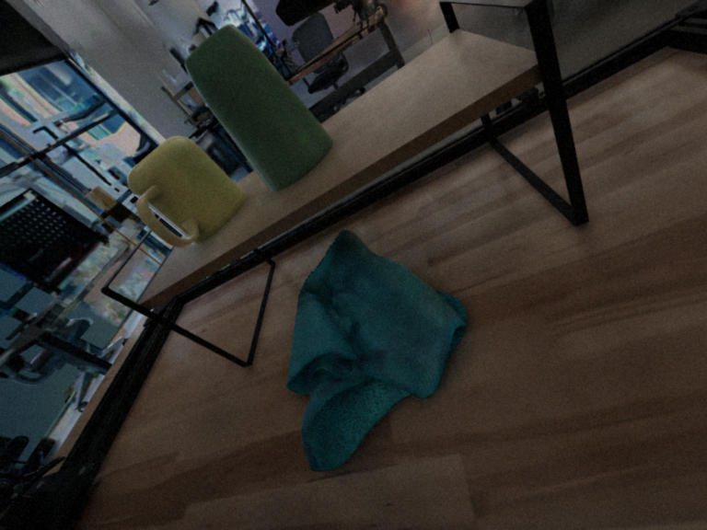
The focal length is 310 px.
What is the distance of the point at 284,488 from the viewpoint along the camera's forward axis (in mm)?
263

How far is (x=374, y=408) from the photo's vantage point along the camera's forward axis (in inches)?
10.27

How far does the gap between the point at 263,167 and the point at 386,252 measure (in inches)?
7.06

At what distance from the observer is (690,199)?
0.235 metres

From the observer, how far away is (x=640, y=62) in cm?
36.7

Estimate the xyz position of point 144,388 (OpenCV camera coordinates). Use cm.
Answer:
(-34.5, 20.4, 51.2)

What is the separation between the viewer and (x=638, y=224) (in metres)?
0.244

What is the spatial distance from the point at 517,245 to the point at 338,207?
294mm

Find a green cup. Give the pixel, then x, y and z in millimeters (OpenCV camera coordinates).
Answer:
(258, 105), at (-80, -133, 260)

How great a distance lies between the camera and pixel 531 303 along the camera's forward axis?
0.820 feet

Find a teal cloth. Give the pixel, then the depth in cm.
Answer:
(341, 339), 29.0 cm

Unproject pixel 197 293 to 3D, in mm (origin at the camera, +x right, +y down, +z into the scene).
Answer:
(-319, 57, 635)

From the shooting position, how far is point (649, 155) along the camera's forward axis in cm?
27.8

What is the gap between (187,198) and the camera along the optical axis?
309 millimetres

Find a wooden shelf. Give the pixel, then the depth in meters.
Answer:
(469, 89), 0.218 meters

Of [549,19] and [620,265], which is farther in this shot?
[620,265]

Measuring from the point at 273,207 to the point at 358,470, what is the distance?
228 millimetres

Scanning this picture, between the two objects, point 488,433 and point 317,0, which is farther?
point 488,433

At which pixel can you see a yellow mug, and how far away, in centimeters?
(170,179), 29.7 centimeters

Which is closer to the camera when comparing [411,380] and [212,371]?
[411,380]

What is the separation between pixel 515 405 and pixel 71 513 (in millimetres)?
540
